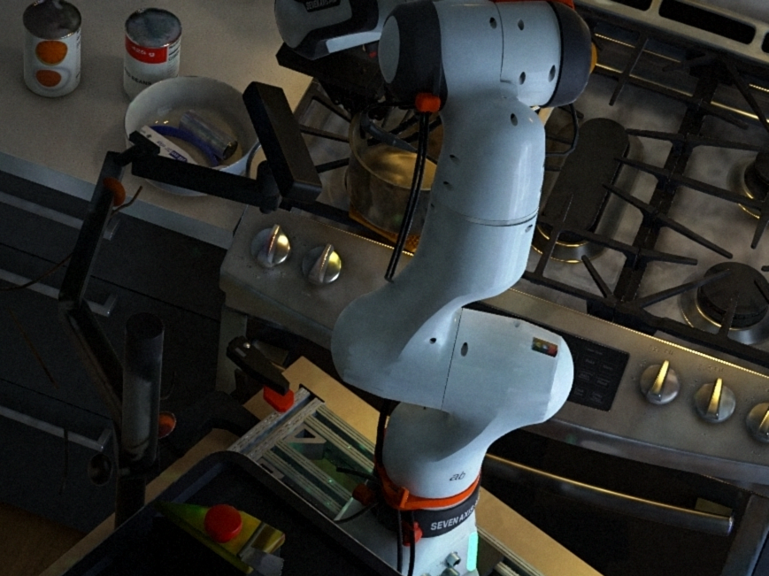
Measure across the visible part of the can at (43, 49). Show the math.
Real size ≈ 7.4 cm
Opposite edges: (23, 49), (80, 49)
Size in the image = 80 - 23 = 57 px
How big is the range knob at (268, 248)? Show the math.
Real size ≈ 5.2 cm
Opposite edges: (253, 256), (289, 238)
Size in the image = sqrt((289 - 253)^2 + (256 - 238)^2) = 40 px
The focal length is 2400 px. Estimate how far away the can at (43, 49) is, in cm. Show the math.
Distance from the camera = focal length * real size / size in the image = 2400 * 7.4 / 57 = 311.6 cm
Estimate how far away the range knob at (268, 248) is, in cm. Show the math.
Distance from the camera = focal length * real size / size in the image = 2400 * 5.2 / 40 = 312.0 cm
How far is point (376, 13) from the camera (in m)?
2.586
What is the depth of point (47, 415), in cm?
358.9
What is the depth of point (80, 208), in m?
3.210
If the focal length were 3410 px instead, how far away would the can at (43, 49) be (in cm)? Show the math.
Distance from the camera = focal length * real size / size in the image = 3410 * 7.4 / 57 = 442.7 cm
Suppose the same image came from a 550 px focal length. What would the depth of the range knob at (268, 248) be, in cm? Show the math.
Distance from the camera = focal length * real size / size in the image = 550 * 5.2 / 40 = 71.5 cm
